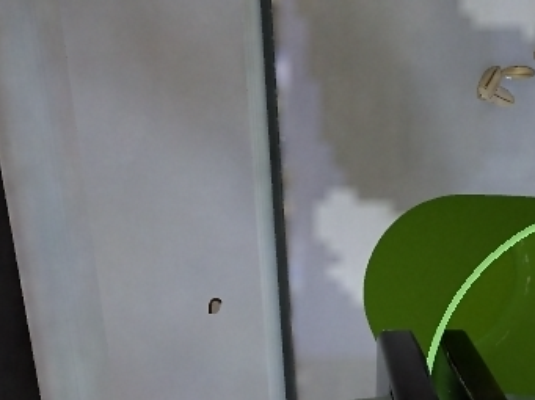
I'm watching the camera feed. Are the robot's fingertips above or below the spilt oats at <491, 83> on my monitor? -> Below.
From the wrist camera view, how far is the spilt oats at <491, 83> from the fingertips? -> Roughly 12.8 centimetres.
